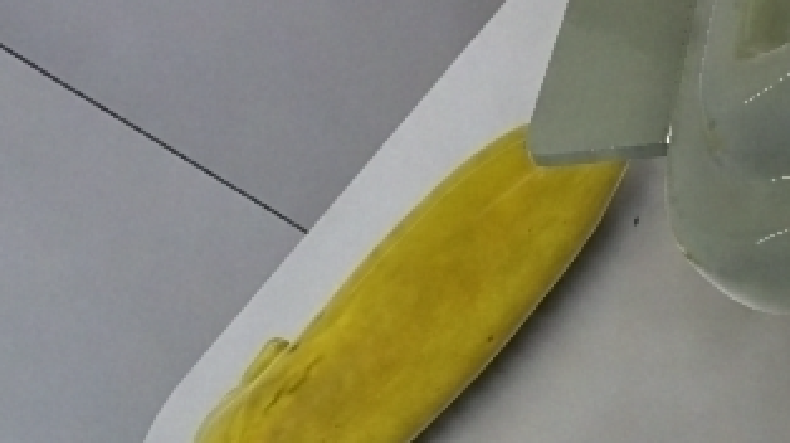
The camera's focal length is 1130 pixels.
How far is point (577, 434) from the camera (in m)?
0.226
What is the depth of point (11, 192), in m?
0.666
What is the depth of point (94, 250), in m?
0.676
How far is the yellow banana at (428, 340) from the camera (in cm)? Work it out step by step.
Actual size ≈ 3.9 cm
Opposite edges: (357, 264), (468, 384)
Size in the image = √((468 - 357)² + (384 - 264)²) = 163 px
Distance = focal length × actual size / size in the image = 1130 × 3.9 / 163 = 27.0 cm
